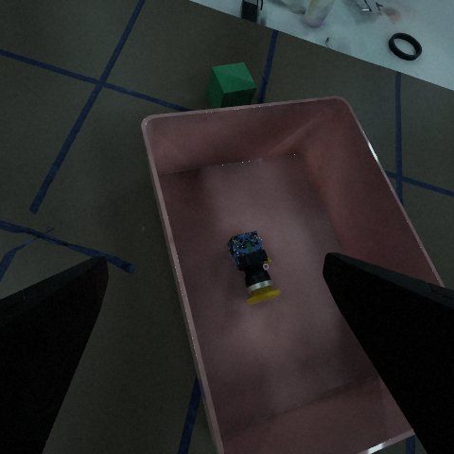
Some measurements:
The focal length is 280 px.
**Question:** The green cube: how far in front of the fingers, along the direction the hand points? Give it in inches.
**Answer:** 12.8 inches

**Question:** If the end effector wanted to touch the surface at column 131, row 368, how should it shift along each of its own axes? Give it in inches.
**Answer:** 2.8 inches to the left, 7.3 inches down, 4.9 inches forward

**Question:** Give the along-axis distance from the fingertip plane to the surface at column 49, row 263. Give it in inches.
**Answer:** 7.3 inches

